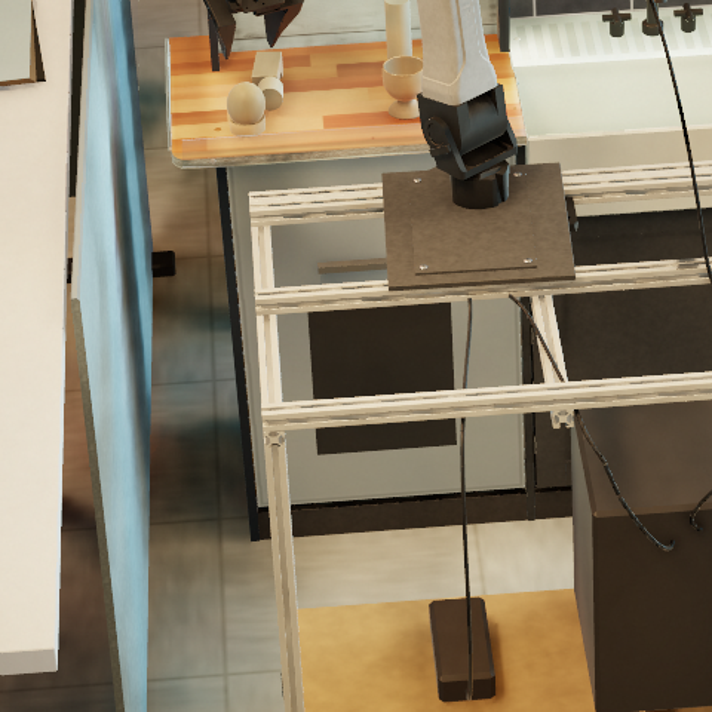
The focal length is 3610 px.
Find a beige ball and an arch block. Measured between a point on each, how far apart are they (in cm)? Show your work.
Beige ball: pixel (242, 98), depth ≈ 401.5 cm
Arch block: pixel (261, 63), depth ≈ 412.3 cm
Offset across the image ≈ 5.1 cm
Depth offset = 412.3 − 401.5 = 10.8 cm
Straight-line distance = √(offset across the image² + depth offset²) = √(5.1² + 10.8²) = 11.9 cm
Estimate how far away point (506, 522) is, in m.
4.327
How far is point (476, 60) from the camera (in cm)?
369.6
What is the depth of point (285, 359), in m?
4.174
